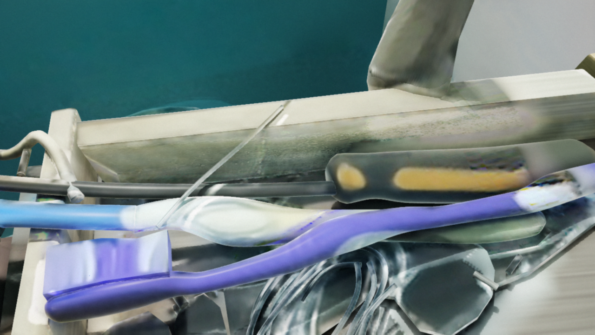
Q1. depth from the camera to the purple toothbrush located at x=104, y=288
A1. Around 11.5 cm

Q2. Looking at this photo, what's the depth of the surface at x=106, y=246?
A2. Around 12.1 cm

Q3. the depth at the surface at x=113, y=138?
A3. Around 15.0 cm

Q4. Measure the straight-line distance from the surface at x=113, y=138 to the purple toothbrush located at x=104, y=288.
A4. Around 5.0 cm

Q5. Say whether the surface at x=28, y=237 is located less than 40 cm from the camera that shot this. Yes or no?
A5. Yes

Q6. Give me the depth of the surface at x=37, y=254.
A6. Around 12.7 cm

